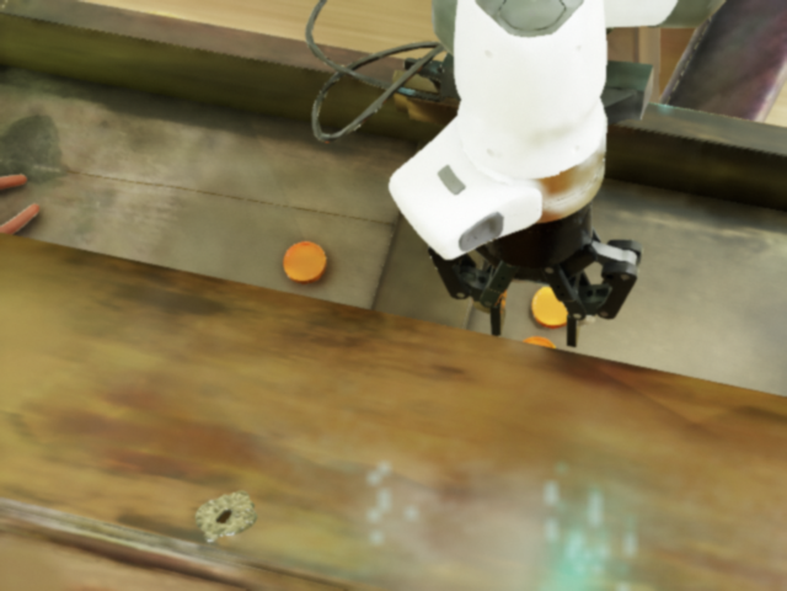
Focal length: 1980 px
- true width of the orange disc seen at x=308, y=254: 0.03 meters.
- 3D dist the red pliers seen at x=20, y=222 to the orange disc seen at x=308, y=254: 0.22 meters.
- the red pliers seen at x=20, y=222 depth estimate: 1.49 meters.
